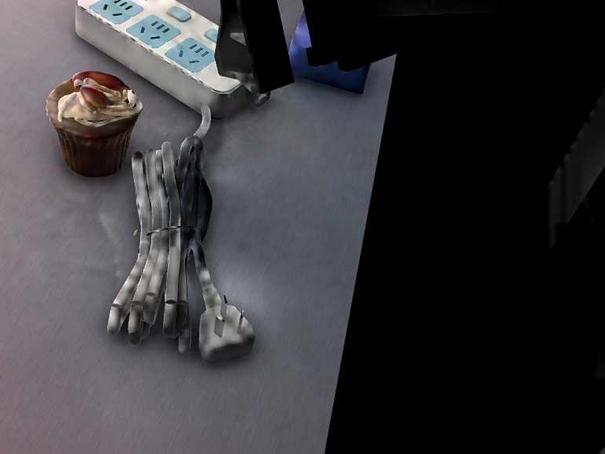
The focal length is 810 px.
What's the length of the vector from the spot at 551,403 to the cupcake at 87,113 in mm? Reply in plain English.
I get 843mm.
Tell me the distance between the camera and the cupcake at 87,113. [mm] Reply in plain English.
It's about 564mm away.
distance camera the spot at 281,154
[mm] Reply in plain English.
It's roughly 652mm from the lens.
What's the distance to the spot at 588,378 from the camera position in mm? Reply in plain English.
Its depth is about 1190mm.
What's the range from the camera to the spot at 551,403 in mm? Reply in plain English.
It's about 1151mm away.
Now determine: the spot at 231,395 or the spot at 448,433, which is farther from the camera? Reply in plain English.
The more distant is the spot at 448,433.
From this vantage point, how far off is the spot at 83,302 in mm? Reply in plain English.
The camera is 531mm from the spot at 83,302.
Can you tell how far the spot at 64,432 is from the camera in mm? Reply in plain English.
That's 472mm.
